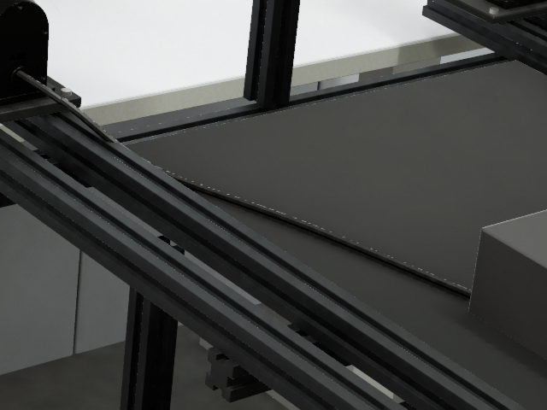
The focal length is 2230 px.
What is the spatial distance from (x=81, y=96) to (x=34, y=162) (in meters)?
0.293

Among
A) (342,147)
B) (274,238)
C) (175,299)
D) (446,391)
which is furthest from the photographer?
(342,147)

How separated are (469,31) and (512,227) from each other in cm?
59.0

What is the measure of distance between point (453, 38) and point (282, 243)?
63.1 centimetres

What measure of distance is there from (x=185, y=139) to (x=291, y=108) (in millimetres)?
139

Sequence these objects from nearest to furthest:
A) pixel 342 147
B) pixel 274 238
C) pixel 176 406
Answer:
pixel 274 238 → pixel 342 147 → pixel 176 406

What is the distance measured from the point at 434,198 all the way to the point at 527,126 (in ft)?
0.643

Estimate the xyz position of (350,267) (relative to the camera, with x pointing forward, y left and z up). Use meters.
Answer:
(1.703, -0.059, -0.048)

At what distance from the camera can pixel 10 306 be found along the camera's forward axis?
3021 mm

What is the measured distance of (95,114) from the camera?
2041 mm

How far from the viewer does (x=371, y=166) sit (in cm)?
187.9

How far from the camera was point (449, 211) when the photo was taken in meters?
1.813

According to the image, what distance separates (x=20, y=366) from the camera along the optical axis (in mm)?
3076

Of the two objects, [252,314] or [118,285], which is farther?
[118,285]

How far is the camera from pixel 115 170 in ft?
5.804

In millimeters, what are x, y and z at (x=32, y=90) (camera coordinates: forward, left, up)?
(1836, 198, 95)

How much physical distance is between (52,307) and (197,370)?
224mm

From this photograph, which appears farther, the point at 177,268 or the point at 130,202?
the point at 130,202

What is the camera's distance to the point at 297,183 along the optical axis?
1.833 meters

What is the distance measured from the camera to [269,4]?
1.944 metres

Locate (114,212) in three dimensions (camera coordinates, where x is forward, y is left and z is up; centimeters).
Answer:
(169.4, 12.1, -0.6)

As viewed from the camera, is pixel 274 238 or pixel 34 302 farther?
pixel 34 302

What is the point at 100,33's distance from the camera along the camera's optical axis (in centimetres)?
219.4
